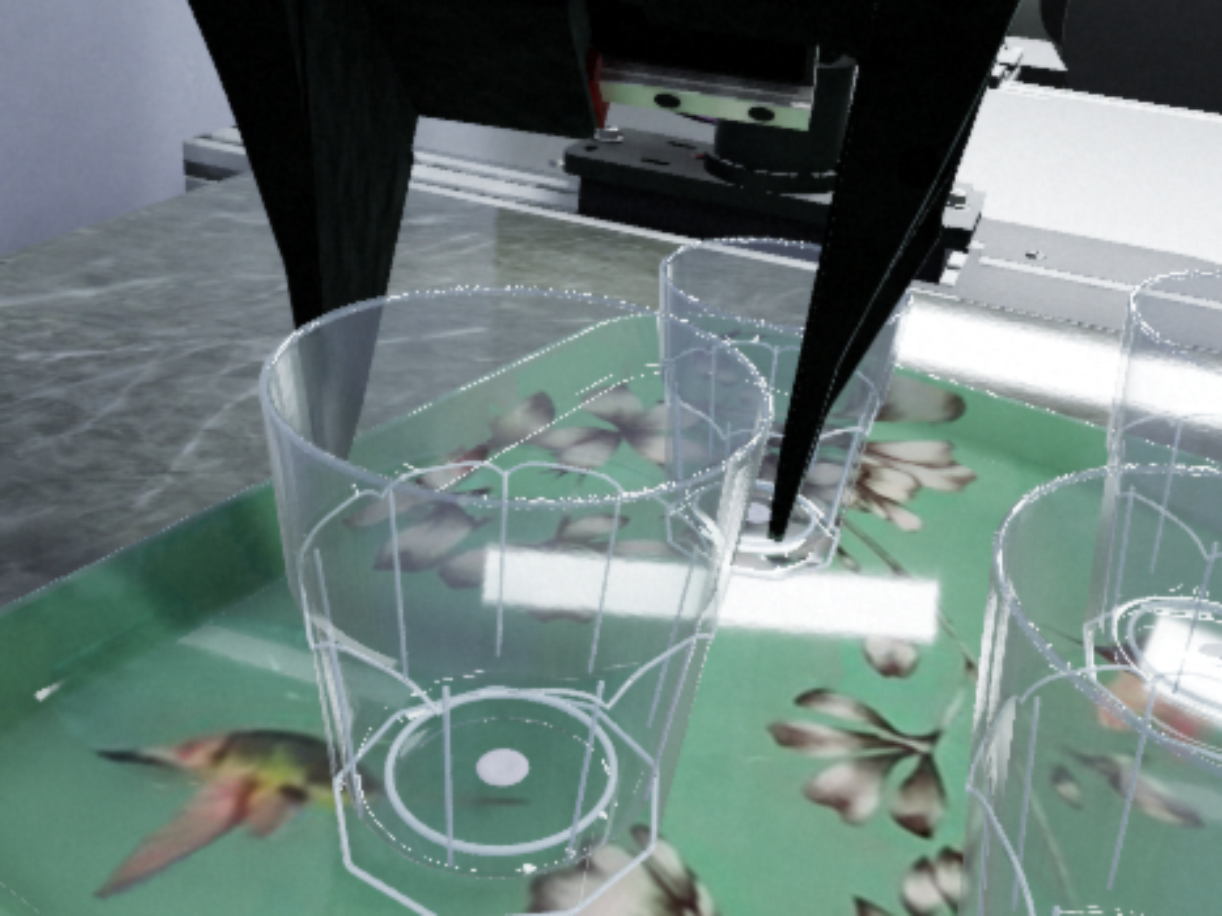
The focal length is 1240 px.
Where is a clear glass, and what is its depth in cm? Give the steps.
Position in the image: (430, 440)
Edges: (498, 285), (593, 902)
Size in pixels = sqrt((593 - 498)^2 + (902 - 285)^2) = 624 px
Physical size ≈ 11.4 cm
Depth = focal length * physical size / size in pixels = 1240 * 11.4 / 624 = 22.7 cm
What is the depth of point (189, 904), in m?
0.212
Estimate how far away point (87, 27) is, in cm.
57.4
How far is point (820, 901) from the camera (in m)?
0.227
